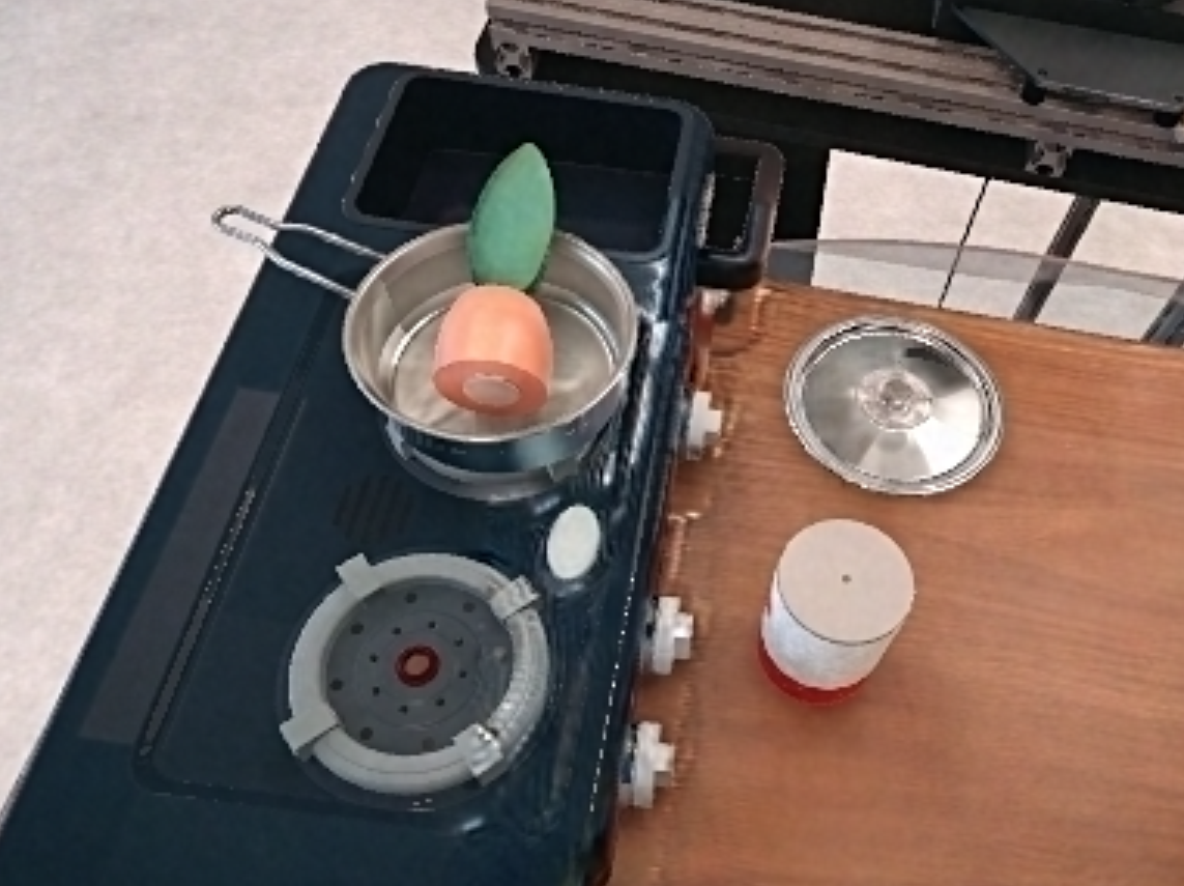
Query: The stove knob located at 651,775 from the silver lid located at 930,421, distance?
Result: about 204 mm
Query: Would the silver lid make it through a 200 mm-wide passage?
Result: yes
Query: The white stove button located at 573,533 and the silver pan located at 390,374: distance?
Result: about 91 mm
